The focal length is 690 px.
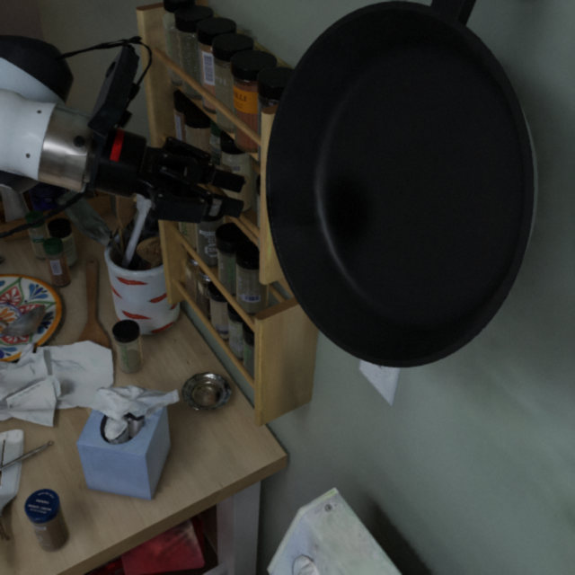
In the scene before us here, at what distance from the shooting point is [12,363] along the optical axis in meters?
1.32

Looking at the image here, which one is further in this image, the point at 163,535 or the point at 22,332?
the point at 22,332

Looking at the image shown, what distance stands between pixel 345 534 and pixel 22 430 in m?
0.67

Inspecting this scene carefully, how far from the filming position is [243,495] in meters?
1.37

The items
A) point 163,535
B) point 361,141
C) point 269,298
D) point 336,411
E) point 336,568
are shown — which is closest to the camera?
point 361,141

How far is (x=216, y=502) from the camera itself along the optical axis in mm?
1192

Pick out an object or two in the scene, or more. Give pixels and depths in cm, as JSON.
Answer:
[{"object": "frying pan", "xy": [420, 240], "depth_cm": 54.6}, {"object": "wooden utensil", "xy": [94, 326], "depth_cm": 142.1}, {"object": "white pasta server", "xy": [140, 202], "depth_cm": 136.1}, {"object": "metal dish", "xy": [198, 395], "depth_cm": 131.2}, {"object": "wooden spice shelf", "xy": [295, 348], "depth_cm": 96.1}, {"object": "light blue tissue box", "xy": [128, 450], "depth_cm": 106.5}]

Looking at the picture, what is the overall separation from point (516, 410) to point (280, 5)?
0.50 meters

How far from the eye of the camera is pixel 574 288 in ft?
1.80

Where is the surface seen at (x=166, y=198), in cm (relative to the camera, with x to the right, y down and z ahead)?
(-13.1, -9.7, 74.5)

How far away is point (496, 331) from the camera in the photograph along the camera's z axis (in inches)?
25.48

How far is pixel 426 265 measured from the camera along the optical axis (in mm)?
545

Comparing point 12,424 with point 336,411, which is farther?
point 12,424

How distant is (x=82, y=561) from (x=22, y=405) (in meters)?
0.32

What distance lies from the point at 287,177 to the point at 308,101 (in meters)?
0.07

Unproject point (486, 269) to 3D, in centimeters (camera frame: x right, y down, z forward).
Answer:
(14.6, -1.3, 50.1)

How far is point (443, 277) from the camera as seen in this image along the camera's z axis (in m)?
0.53

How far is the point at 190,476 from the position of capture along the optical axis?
1187mm
